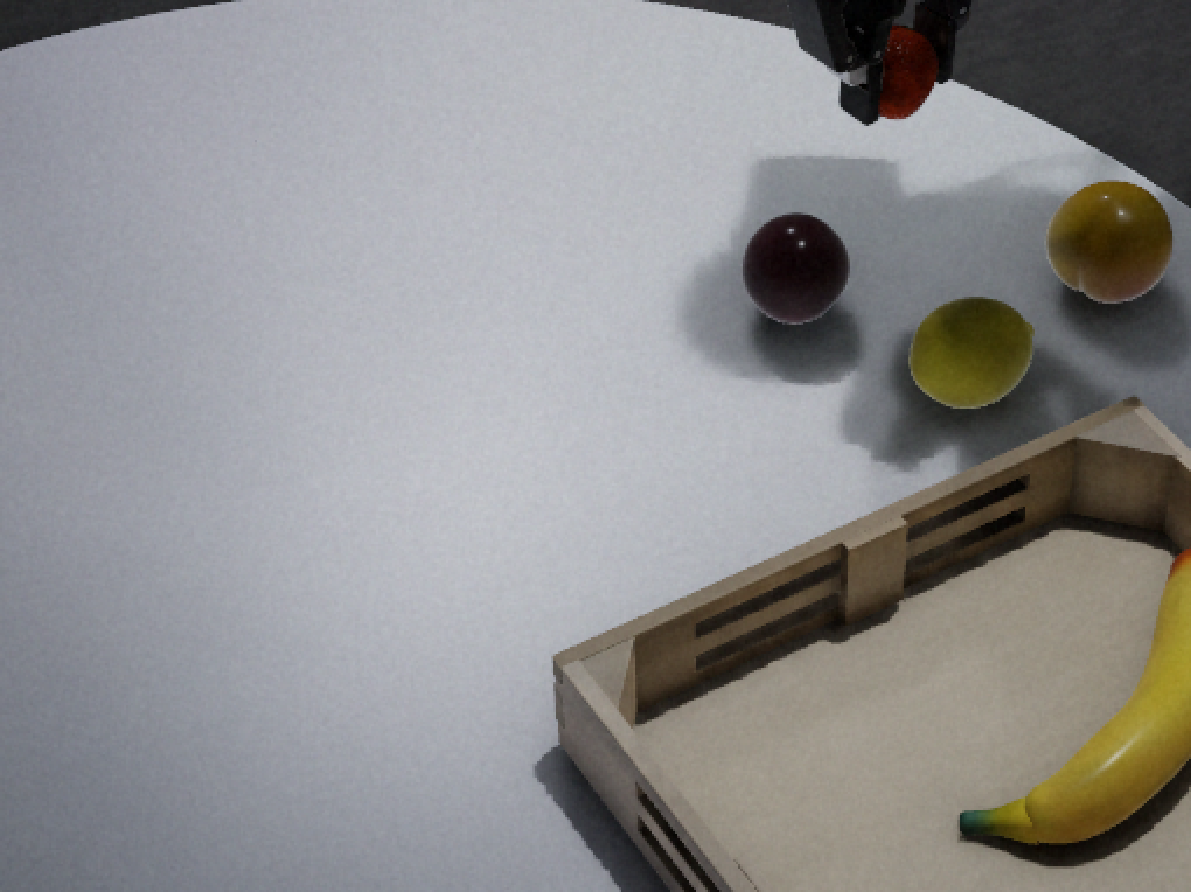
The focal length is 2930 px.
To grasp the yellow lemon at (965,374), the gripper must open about 0.05 metres.
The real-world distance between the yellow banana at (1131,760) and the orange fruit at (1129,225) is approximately 0.32 metres.
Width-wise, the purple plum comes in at 0.05 metres.
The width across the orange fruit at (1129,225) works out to 0.06 metres.
